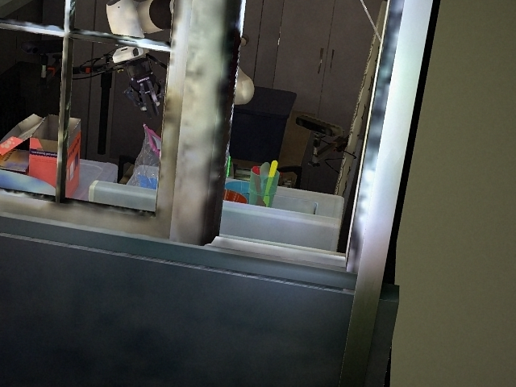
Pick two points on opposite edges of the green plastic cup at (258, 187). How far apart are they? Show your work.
Physical size ≈ 8.2 cm
Edge pixels: (249, 186), (276, 189)
Size in the image = √((276 - 249)² + (189 - 186)²) = 27 px
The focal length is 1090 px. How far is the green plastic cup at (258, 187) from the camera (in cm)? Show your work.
Distance from the camera = focal length × physical size / size in the image = 1090 × 8.2 / 27 = 331.0 cm
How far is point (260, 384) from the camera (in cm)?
273.2
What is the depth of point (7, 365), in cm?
280.9
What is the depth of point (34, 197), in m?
2.68
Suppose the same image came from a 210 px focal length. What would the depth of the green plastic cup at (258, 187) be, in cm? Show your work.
Distance from the camera = focal length × physical size / size in the image = 210 × 8.2 / 27 = 63.8 cm
